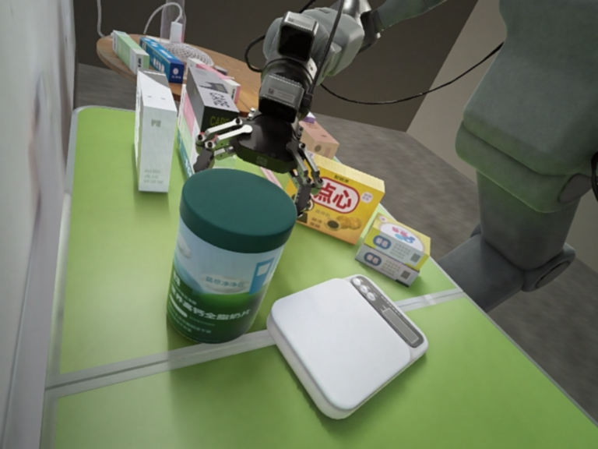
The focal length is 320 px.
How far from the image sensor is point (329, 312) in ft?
1.250

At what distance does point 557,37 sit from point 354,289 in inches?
16.97

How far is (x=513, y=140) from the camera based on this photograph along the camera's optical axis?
0.480m

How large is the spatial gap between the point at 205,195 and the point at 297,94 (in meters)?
0.138

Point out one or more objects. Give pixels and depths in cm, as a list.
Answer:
- green tin [200, 303]: 29.9 cm
- white kitchen scale [336, 350]: 34.2 cm
- green canister [261, 209]: 28.5 cm

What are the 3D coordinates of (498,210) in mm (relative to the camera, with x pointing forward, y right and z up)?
(661, 412, 30)

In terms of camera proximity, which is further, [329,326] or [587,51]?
[587,51]

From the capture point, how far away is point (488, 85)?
510 millimetres

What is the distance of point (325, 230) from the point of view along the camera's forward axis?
1.860ft

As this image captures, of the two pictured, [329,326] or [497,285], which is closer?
[329,326]

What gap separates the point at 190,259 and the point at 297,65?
0.919 ft

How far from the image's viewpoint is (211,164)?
342 millimetres

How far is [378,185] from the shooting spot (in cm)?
52.2

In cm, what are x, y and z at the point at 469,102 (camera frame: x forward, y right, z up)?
(54.1, 28.9, 20.6)

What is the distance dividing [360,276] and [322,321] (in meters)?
0.132

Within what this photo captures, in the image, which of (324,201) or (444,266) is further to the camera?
(444,266)

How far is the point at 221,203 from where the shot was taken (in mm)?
272

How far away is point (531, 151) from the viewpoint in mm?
460
